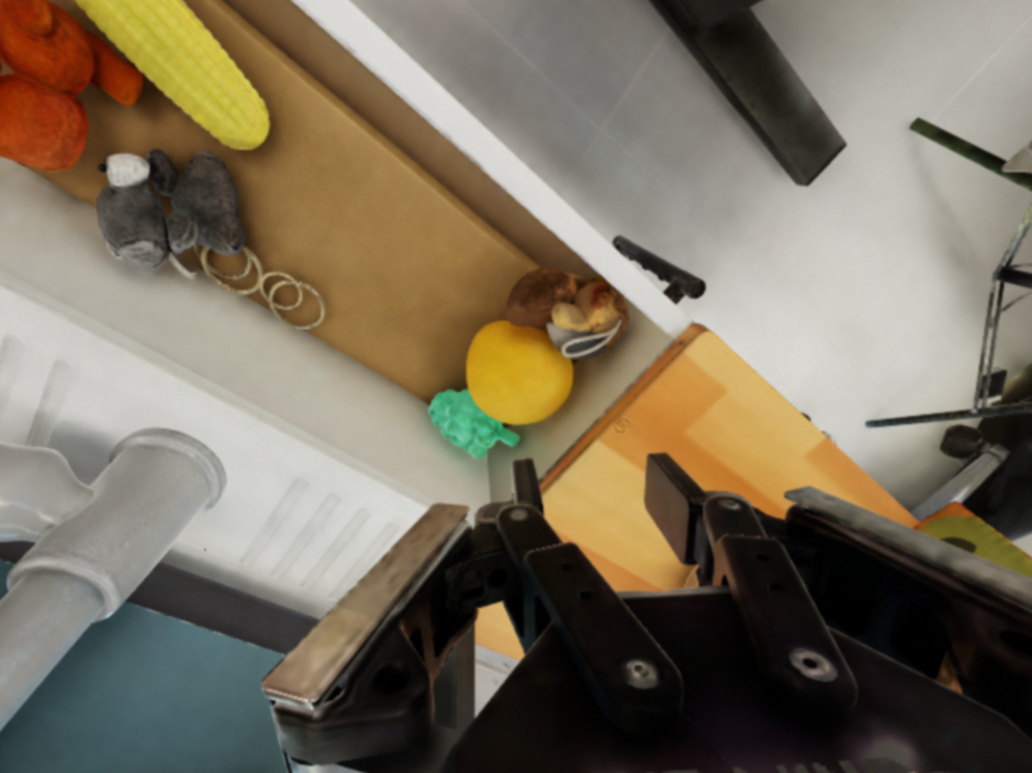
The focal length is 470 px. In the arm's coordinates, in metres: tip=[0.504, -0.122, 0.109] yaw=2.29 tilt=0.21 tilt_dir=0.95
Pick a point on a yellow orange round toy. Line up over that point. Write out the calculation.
Yellow orange round toy: at (500, 380)
Spot straight below the gripper: (542, 358)
Offset right in the image: about -0.024 m
Offset up in the image: about -0.011 m
Image right, in the arm's axes = (cos(yaw), sin(yaw)) = (cos(2.29), sin(2.29)) = (-0.659, 0.752)
Image up, in the arm's axes = (-sin(yaw), cos(yaw)) = (-0.752, -0.659)
Move = offset right * image right + offset up * image up = -0.024 * (-0.659, 0.752) + (-0.011) * (-0.752, -0.659) = (0.024, -0.011) m
New position = tip + move = (0.504, -0.122) + (0.024, -0.011) = (0.528, -0.133) m
Distance to move = sqrt(0.024^2 + (-0.011)^2) = 0.026 m
Already lined up (within 0.02 m)? 0.026 >= 0.02, so no
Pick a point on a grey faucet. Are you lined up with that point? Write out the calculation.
Grey faucet: at (49, 511)
Spot straight below the gripper: (542, 358)
Offset right in the image: about -0.201 m
Offset up in the image: about -0.009 m
Image right, in the arm's axes = (cos(yaw), sin(yaw)) = (cos(2.29), sin(2.29)) = (-0.659, 0.752)
Image up, in the arm's axes = (-sin(yaw), cos(yaw)) = (-0.752, -0.659)
Move = offset right * image right + offset up * image up = -0.201 * (-0.659, 0.752) + (-0.009) * (-0.752, -0.659) = (0.139, -0.145) m
New position = tip + move = (0.504, -0.122) + (0.139, -0.145) = (0.643, -0.267) m
Distance to move = sqrt(0.139^2 + (-0.145)^2) = 0.201 m
Lined up (within 0.02 m)? 0.201 >= 0.02, so no
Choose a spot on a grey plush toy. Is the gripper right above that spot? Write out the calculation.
Grey plush toy: at (198, 203)
Spot straight below the gripper: (542, 358)
Offset right in the image: about -0.173 m
Offset up in the image: about 0.083 m
Image right, in the arm's axes = (cos(yaw), sin(yaw)) = (cos(2.29), sin(2.29)) = (-0.659, 0.752)
Image up, in the arm's axes = (-sin(yaw), cos(yaw)) = (-0.752, -0.659)
Move = offset right * image right + offset up * image up = -0.173 * (-0.659, 0.752) + 0.083 * (-0.752, -0.659) = (0.052, -0.185) m
New position = tip + move = (0.504, -0.122) + (0.052, -0.185) = (0.556, -0.307) m
Distance to move = sqrt(0.052^2 + (-0.185)^2) = 0.192 m
Lined up (within 0.02 m)? 0.192 >= 0.02, so no
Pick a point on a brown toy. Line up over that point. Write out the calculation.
Brown toy: at (563, 296)
Spot straight below the gripper: (542, 358)
Offset right in the image: about 0.013 m
Offset up in the image: about 0.033 m
Image right, in the arm's axes = (cos(yaw), sin(yaw)) = (cos(2.29), sin(2.29)) = (-0.659, 0.752)
Image up, in the arm's axes = (-sin(yaw), cos(yaw)) = (-0.752, -0.659)
Move = offset right * image right + offset up * image up = 0.013 * (-0.659, 0.752) + 0.033 * (-0.752, -0.659) = (-0.033, -0.012) m
New position = tip + move = (0.504, -0.122) + (-0.033, -0.012) = (0.471, -0.134) m
Distance to move = sqrt((-0.033)^2 + (-0.012)^2) = 0.035 m
Already lined up (within 0.02 m)? 0.035 >= 0.02, so no
